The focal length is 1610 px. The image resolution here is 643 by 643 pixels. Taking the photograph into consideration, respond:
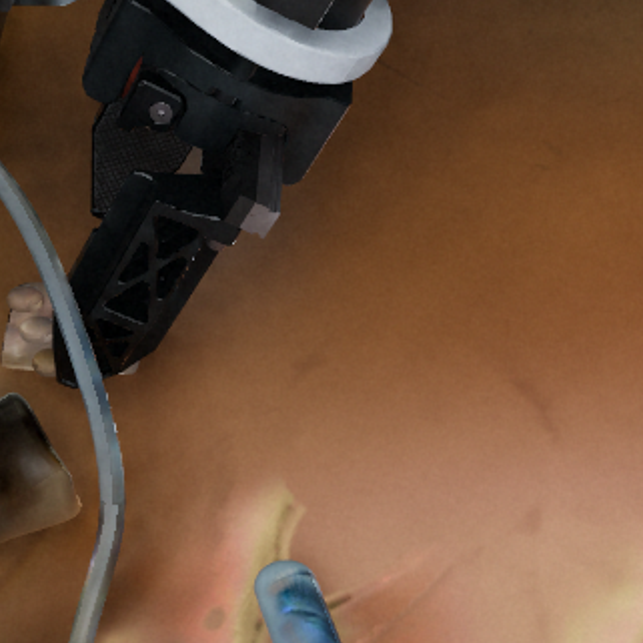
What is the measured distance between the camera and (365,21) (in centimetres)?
39.0

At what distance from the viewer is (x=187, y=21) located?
37.8 centimetres

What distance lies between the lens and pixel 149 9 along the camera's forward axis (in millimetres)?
378

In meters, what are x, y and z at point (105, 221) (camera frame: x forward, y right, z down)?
(0.386, -0.052, -0.024)

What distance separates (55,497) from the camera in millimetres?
386

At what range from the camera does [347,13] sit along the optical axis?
1.238 feet

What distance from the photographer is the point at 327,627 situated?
0.37 meters

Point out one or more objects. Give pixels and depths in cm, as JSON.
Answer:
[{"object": "blue stick", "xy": [297, 607], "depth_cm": 37.5}, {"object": "dark rounded block", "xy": [3, 445], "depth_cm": 38.2}]

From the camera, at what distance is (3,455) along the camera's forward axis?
381 millimetres

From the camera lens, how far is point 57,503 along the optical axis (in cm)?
38.8
